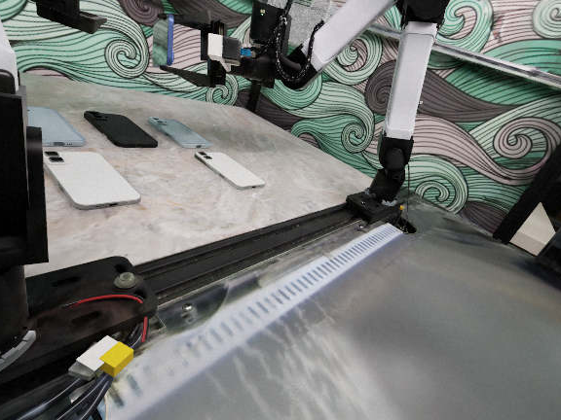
If you stretched a string from the light blue phone case located at (172, 129) straight to the black phone case located at (114, 122), how long would it be (mm)? Just the number.
107
If you stretched a string from the spot at (139, 212) straight to the spot at (353, 16), how long would it be (mm)? Just the number.
465
If you stretched a string from the spot at (450, 12) straight to the spot at (525, 401), how long would it be (mm)? Just the number.
896
If you stretched a string from the spot at (330, 71) straight to the spot at (112, 266), how long would it be (mm)? Just the number.
968
